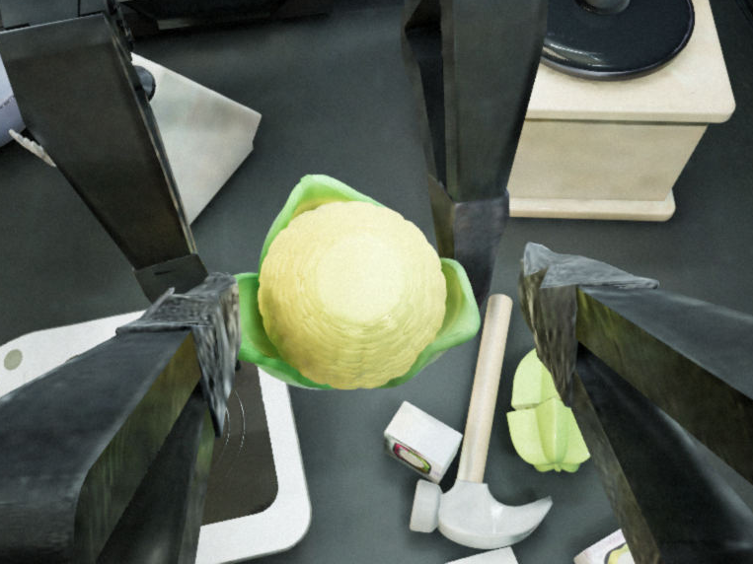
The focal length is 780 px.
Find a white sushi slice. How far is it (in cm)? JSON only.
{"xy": [422, 448], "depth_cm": 42.0}
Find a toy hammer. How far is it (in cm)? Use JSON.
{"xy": [459, 507], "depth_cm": 41.5}
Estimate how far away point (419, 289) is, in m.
0.138
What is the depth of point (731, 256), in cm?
51.8
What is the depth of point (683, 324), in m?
0.102
